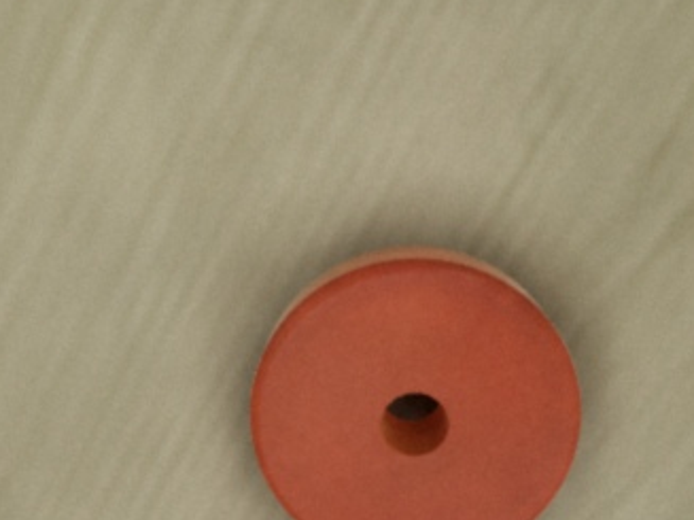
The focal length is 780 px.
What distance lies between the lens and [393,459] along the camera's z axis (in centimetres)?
8.7

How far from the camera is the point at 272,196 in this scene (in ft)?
0.302

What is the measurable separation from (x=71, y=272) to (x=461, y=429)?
0.050m

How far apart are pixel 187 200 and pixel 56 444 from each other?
0.036 meters

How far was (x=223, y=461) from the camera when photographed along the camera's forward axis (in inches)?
3.90

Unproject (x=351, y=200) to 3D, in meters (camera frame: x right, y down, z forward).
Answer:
(0.001, -0.007, 0.092)

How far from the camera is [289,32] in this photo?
8.8 cm

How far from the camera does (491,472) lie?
3.42 inches

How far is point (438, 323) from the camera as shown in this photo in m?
0.084

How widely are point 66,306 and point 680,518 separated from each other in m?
0.082

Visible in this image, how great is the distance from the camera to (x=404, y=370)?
8.5cm

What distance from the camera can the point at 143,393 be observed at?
98 millimetres

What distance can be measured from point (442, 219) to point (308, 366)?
0.92 inches

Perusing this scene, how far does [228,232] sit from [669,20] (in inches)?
2.17

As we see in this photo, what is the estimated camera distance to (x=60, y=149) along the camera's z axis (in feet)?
0.302

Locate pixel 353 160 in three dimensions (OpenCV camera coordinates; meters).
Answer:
(0.001, -0.011, 0.091)

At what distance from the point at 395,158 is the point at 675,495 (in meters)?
0.056

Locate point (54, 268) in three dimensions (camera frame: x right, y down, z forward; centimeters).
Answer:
(-3.5, 0.1, 9.5)
